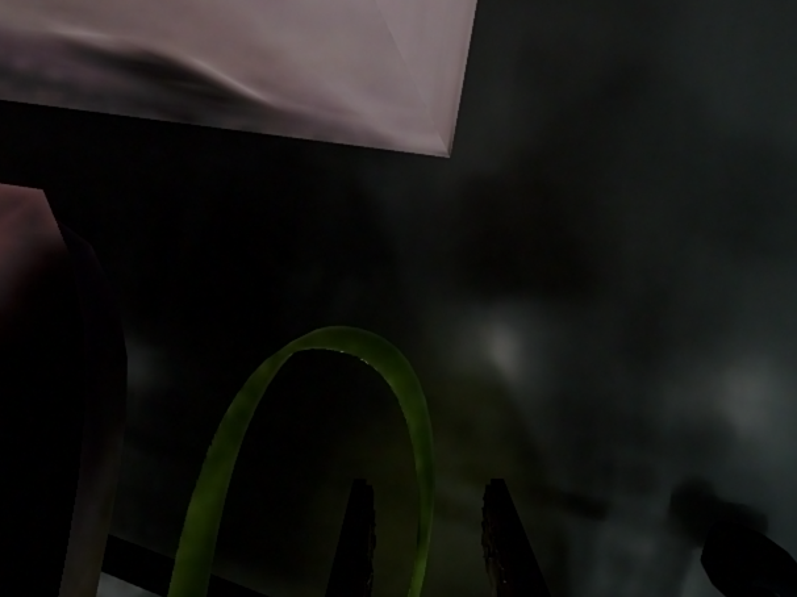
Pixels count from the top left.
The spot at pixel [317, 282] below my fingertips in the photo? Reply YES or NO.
NO
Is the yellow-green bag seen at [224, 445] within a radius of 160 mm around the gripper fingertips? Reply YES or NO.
YES
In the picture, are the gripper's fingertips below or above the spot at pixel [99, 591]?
above
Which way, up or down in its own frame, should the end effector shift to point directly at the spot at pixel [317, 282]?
up
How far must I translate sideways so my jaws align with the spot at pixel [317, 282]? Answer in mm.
left: 77 mm
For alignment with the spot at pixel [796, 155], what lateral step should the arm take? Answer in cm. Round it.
right: 22 cm
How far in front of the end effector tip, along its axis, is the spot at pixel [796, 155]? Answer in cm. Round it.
13 cm
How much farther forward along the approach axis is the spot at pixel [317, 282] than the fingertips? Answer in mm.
179 mm
